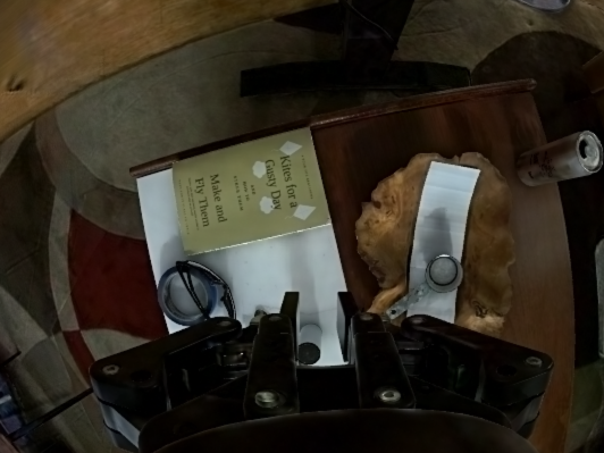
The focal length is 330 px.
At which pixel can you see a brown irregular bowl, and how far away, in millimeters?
(481, 234), 433 millimeters

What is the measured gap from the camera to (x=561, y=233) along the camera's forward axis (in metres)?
0.439

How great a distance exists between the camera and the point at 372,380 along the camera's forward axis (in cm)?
6.9

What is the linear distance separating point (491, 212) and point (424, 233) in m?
0.106

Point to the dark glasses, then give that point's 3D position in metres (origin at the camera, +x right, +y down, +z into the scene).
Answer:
(210,276), at (-0.128, 0.071, 0.448)

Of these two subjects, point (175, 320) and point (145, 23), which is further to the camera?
point (145, 23)

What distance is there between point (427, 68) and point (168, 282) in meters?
0.753

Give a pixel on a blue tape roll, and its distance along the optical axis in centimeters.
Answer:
(199, 318), 46.3 centimeters

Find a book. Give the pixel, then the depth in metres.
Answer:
(277, 189), 0.441 metres

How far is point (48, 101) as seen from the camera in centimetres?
96.5

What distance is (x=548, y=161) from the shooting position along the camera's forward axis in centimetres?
35.1

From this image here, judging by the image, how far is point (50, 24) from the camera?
970 mm

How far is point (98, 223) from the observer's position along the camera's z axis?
926 mm

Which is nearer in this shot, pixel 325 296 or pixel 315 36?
pixel 325 296

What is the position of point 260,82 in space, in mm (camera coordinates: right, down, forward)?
(-105, -359, 764)

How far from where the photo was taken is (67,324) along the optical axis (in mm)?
945

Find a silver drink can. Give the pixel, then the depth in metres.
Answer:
(563, 164), 0.321 metres

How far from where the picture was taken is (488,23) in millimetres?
822

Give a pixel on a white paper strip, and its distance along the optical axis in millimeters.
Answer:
[437,196], 434 millimeters

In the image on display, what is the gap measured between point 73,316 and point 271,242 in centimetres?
94.2

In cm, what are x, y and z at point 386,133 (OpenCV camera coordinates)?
(12.5, -13.7, 46.2)

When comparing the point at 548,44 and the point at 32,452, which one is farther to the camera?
the point at 32,452

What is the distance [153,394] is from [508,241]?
1.549 feet
